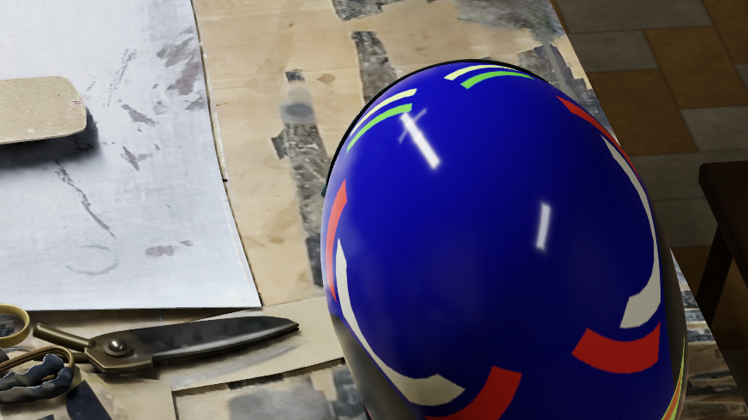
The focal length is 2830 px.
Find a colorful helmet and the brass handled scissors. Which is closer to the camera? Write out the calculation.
Colorful helmet: pixel (516, 286), depth ~ 187.7 cm
Brass handled scissors: pixel (101, 351), depth ~ 209.0 cm
Compare the depths: 187.7 < 209.0
Closer to the camera: colorful helmet
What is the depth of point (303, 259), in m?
2.236
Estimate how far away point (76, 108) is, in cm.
236.6
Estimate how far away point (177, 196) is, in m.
2.295
